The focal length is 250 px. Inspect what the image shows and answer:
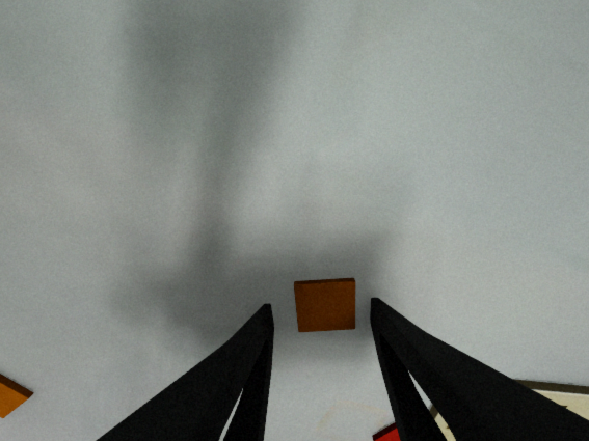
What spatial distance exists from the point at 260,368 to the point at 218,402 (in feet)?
0.14

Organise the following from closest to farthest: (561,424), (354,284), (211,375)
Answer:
1. (561,424)
2. (211,375)
3. (354,284)

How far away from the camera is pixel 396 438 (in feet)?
0.42

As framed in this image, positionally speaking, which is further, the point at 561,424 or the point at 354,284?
the point at 354,284

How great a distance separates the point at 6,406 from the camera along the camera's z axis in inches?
5.08

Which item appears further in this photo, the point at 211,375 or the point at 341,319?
the point at 341,319

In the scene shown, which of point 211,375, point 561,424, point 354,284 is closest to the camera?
point 561,424

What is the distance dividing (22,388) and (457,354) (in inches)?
7.87

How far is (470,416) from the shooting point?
4.0 cm

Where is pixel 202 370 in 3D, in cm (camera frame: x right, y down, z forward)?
(-2.2, 4.1, 6.0)

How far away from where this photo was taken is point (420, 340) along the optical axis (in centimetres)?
6.4

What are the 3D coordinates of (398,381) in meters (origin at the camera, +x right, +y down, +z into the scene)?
(0.037, 0.062, 0.081)

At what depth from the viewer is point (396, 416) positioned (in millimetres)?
78

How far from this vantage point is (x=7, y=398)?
0.13 metres

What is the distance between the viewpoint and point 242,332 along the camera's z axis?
7.9 centimetres

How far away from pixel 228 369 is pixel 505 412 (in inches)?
2.24

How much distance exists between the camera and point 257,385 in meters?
0.09

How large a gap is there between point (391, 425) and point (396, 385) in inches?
3.15

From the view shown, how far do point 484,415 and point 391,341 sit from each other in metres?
0.04

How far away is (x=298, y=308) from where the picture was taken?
10.3cm

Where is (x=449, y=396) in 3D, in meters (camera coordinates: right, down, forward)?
(0.032, 0.039, 0.046)

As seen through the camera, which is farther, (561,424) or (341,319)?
(341,319)
